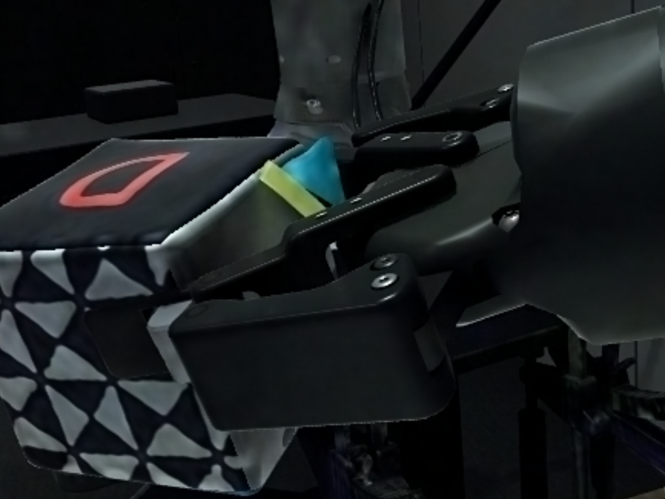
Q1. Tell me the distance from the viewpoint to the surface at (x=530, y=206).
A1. 19.1 centimeters

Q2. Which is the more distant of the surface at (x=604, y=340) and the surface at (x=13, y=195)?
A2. the surface at (x=13, y=195)

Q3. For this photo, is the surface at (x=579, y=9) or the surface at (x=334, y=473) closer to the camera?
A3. the surface at (x=334, y=473)

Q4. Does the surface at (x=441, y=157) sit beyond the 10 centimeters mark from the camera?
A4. yes

